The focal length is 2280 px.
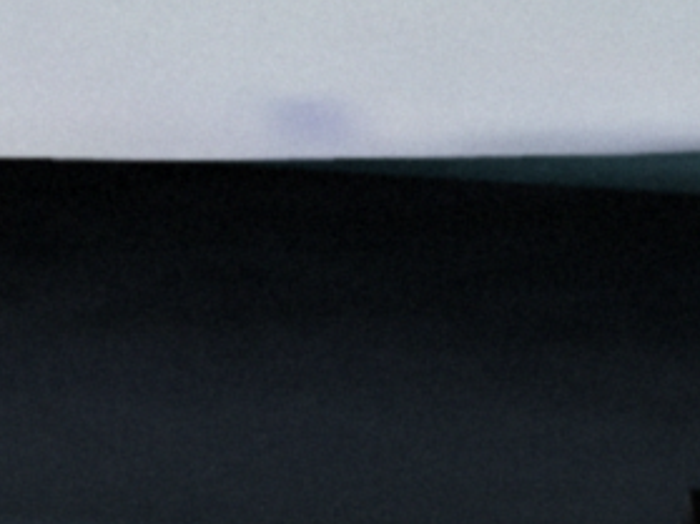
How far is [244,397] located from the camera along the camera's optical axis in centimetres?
18.8

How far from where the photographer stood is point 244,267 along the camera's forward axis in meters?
0.202

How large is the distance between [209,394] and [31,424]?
0.015 m

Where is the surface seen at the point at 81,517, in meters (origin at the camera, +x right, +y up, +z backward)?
(-0.021, -0.020, -0.175)

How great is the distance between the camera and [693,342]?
0.200m

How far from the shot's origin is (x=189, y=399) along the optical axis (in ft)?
0.613

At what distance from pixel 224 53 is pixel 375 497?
37 millimetres

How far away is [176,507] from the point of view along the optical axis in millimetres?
177

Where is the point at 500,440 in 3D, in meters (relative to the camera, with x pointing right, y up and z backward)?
(0.012, -0.015, -0.187)

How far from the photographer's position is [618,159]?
21.2cm

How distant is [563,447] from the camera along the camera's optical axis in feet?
0.613

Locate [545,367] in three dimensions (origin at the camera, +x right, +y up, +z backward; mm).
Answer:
(17, -9, -195)

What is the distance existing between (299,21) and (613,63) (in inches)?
1.00

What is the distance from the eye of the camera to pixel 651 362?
0.197m

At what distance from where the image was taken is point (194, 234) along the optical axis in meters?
0.205
